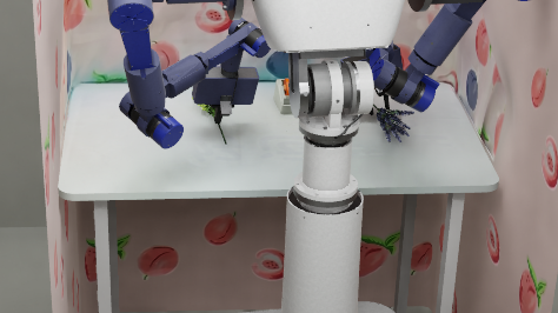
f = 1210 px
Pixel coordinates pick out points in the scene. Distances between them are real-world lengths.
The distance of the spot at pixel (228, 90) from the spot at pixel (254, 290) is about 87 cm.
The distance from the camera to the spot at pixel (254, 290) is 359 cm.
From the lens, the spot at pixel (105, 52) is about 320 cm away.
